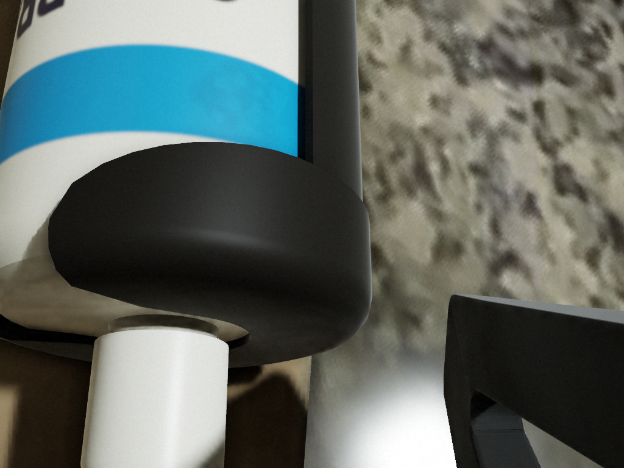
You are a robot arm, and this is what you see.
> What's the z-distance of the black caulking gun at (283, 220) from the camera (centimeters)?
7.2
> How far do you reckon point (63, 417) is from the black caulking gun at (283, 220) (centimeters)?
5.8
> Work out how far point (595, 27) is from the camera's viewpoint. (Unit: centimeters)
19.8
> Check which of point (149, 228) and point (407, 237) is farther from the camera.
point (407, 237)
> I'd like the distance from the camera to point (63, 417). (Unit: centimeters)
10.7
